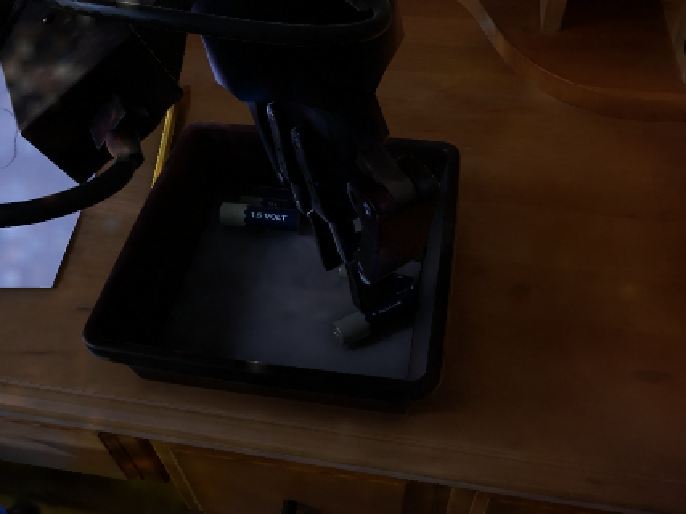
Camera distance of the battery at pixel [272, 204]?
[1] 21.2 cm [2] 83.2 cm [3] 42.0 cm
Answer: [3] 42.0 cm
What is the direct line distance between the surface at [331, 363] and the battery at pixel [272, 204]?
[1] 19.5 cm [2] 11.8 cm
Answer: [2] 11.8 cm
For the log: distance between the surface at [349, 134] and the surface at [5, 52]?
[1] 6.6 cm [2] 19.3 cm [3] 11.3 cm [4] 33.2 cm
Answer: [3] 11.3 cm
How far back from the lens is the surface at [208, 42]?
[1] 23.5 cm [2] 35.9 cm
Answer: [1] 23.5 cm
depth from camera for the surface at [349, 134]
[1] 24.1 cm [2] 8.7 cm [3] 14.5 cm [4] 40.1 cm
Answer: [1] 24.1 cm
Estimate the distance from the camera to the surface at [352, 50].
[1] 13.4 cm [2] 37.9 cm [3] 7.9 cm [4] 22.5 cm
Answer: [4] 22.5 cm
what depth is the surface at [5, 52] at
[1] 18.2 cm [2] 26.8 cm
Answer: [1] 18.2 cm
How far does the camera sit from the surface at [29, 203]?
[1] 47.0 cm [2] 12.7 cm [3] 24.4 cm
Answer: [2] 12.7 cm
